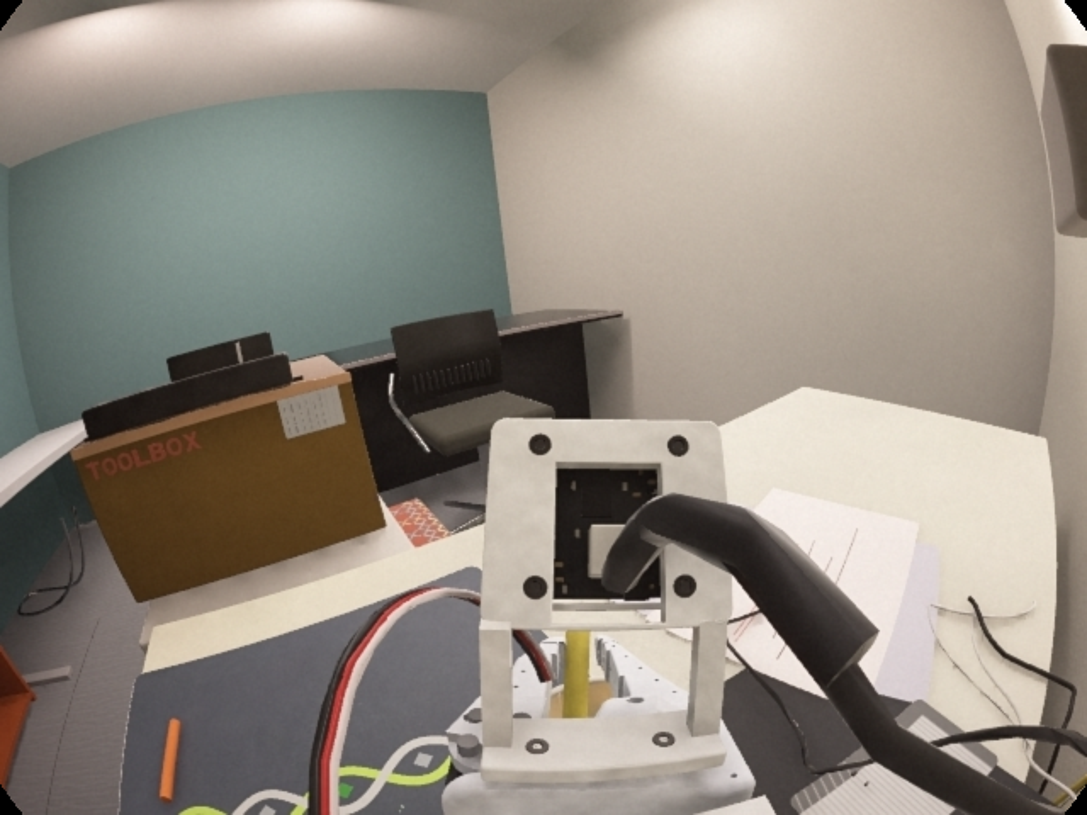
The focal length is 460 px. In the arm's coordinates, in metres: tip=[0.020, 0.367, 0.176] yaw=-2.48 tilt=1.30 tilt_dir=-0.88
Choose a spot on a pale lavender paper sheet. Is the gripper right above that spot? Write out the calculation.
Pale lavender paper sheet: pixel (912, 671)
Going straight down, the gripper lands at: (571, 756)
Offset right in the picture ~ 0.254 m
Offset up in the picture ~ 0.023 m
Picture right, in the arm's axes = (cos(yaw), sin(yaw)) = (cos(-2.48), sin(-2.48)) = (-0.789, -0.614)
Picture up, in the arm's axes = (-sin(yaw), cos(yaw)) = (0.614, -0.789)
Move = offset right * picture right + offset up * picture up = 0.254 * (-0.789, -0.614) + 0.023 * (0.614, -0.789) = (-0.186, -0.174) m
New position = tip + move = (0.020, 0.367) + (-0.186, -0.174) = (-0.166, 0.193) m
Length of the move = sqrt((-0.186)**2 + (-0.174)**2) = 0.255 m
Lined up (within 0.02 m)? 0.255 >= 0.02, so no
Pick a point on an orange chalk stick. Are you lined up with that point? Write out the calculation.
Orange chalk stick: pixel (172, 747)
Going straight down, the gripper lands at: (571, 756)
Offset right in the picture ~ -0.301 m
Offset up in the picture ~ -0.020 m
Picture right, in the arm's axes = (cos(yaw), sin(yaw)) = (cos(-2.48), sin(-2.48)) = (-0.789, -0.614)
Picture up, in the arm's axes = (-sin(yaw), cos(yaw)) = (0.614, -0.789)
Move = offset right * picture right + offset up * picture up = -0.301 * (-0.789, -0.614) + (-0.020) * (0.614, -0.789) = (0.225, 0.201) m
New position = tip + move = (0.020, 0.367) + (0.225, 0.201) = (0.245, 0.568) m
Length of the move = sqrt(0.225**2 + 0.201**2) = 0.302 m
Lined up (within 0.02 m)? 0.302 >= 0.02, so no
